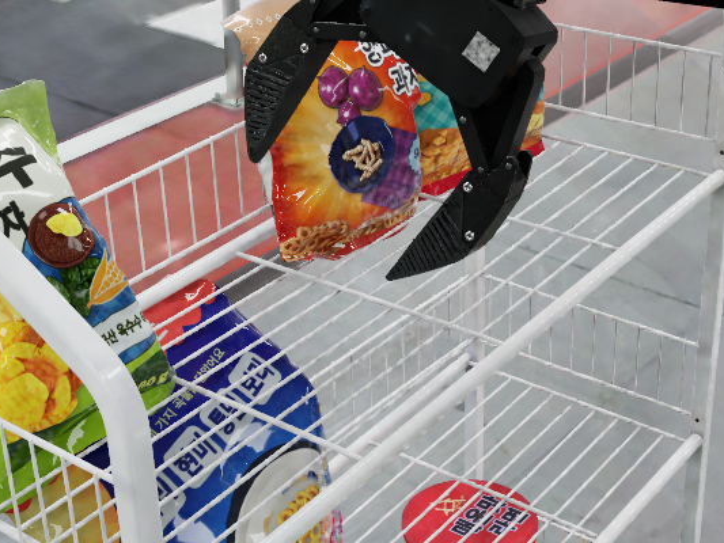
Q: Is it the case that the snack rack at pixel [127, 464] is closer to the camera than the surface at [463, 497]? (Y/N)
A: Y.
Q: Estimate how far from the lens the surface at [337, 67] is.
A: Around 101.1 cm.
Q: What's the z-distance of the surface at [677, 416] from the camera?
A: Around 244.2 cm.
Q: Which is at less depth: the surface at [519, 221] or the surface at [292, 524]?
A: The surface at [292, 524].
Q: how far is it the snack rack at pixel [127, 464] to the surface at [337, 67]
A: Around 44.7 cm.
